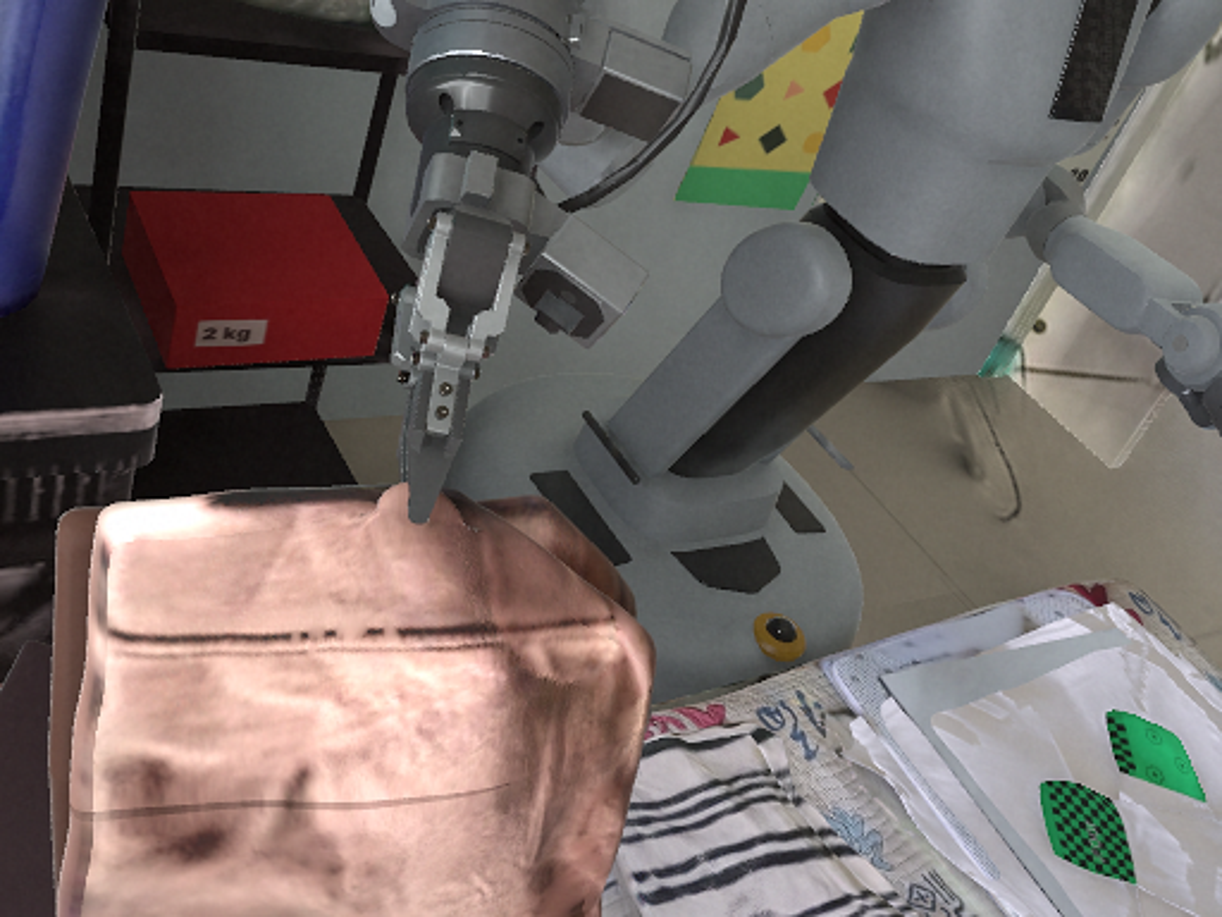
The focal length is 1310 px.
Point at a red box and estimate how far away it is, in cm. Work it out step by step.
Pixel: (309, 273)
Edges: (131, 279), (379, 279)
Size in pixels = 379 - 131 = 248 px
True size ≈ 25.8 cm
Distance = focal length × true size / size in pixels = 1310 × 25.8 / 248 = 136.3 cm
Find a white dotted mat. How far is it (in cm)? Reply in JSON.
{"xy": [1046, 610], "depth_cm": 152.3}
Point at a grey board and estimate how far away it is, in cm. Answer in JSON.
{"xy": [1015, 669], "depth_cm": 140.2}
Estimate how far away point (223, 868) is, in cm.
55.5
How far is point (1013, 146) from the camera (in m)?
1.224
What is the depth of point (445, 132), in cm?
56.3
